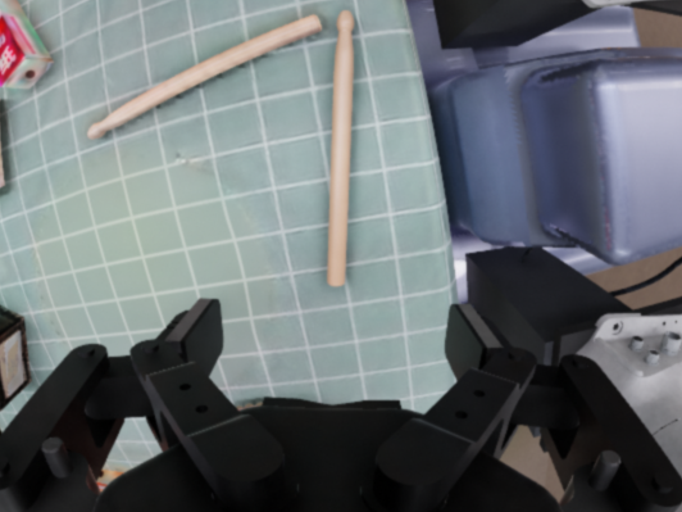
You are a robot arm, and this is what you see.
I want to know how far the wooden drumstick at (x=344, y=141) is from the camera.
31.3 cm
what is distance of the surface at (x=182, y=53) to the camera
30.5 cm
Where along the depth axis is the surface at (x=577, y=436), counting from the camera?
7.9 cm
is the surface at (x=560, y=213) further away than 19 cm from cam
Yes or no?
yes
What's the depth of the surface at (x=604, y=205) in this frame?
32.5 cm
